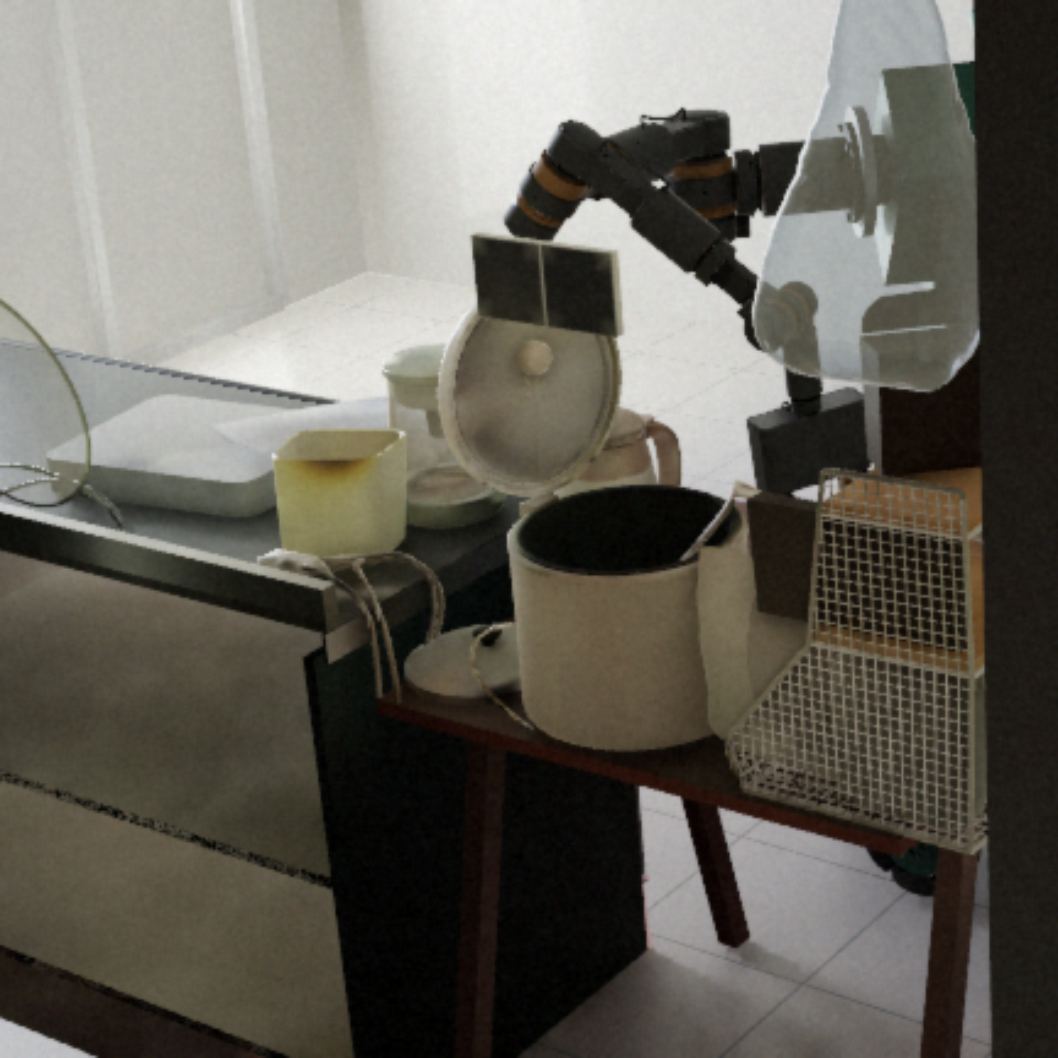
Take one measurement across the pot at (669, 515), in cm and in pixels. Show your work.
True size ≈ 10.7 cm
Edge pixels: (619, 484), (619, 575)
Apparent size = 575 - 484 = 91 px
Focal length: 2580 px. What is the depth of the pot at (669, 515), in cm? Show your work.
Distance from the camera = focal length * true size / apparent size = 2580 * 10.7 / 91 = 303.4 cm
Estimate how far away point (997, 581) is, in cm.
234.8
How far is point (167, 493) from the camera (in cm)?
332.2
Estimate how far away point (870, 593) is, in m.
2.484
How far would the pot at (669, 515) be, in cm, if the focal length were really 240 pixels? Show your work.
Distance from the camera = focal length * true size / apparent size = 240 * 10.7 / 91 = 28.2 cm
